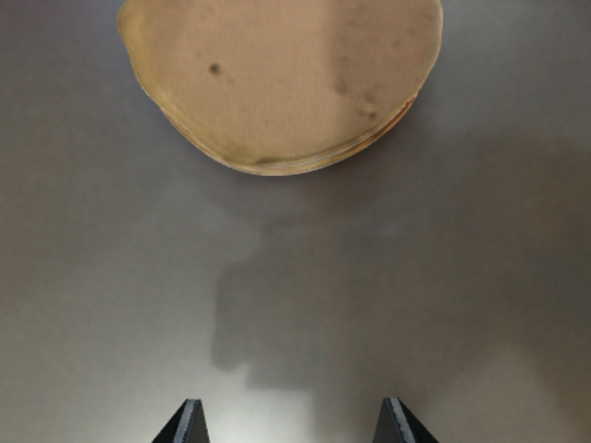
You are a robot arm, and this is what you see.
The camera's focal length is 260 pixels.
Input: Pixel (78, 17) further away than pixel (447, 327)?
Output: Yes.
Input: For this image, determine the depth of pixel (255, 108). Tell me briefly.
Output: Approximately 5in.
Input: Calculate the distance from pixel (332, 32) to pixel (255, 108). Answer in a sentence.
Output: The distance is about 2in.
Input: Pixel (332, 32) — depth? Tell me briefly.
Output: 5in.
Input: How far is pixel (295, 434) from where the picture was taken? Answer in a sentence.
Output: I'd say 5in.
